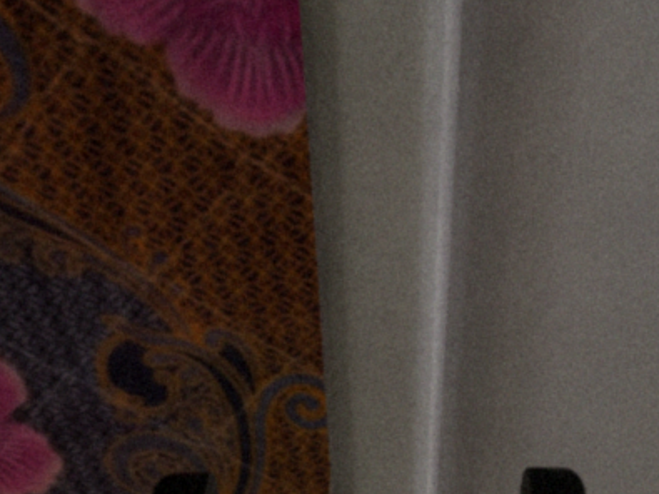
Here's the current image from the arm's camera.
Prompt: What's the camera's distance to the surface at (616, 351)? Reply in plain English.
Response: Approximately 14.3 centimetres.

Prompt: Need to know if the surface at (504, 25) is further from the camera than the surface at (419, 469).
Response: no

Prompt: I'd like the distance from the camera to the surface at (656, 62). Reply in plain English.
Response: Roughly 11.1 centimetres.

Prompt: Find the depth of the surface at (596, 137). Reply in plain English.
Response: Approximately 11.8 centimetres.

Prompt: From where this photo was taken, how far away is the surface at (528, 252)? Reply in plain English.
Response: Its depth is about 13.1 centimetres.

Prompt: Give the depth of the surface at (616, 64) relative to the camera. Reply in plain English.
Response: Around 11.1 centimetres.

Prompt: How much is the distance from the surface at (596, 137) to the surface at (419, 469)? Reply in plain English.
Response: Roughly 6.6 centimetres in a straight line.

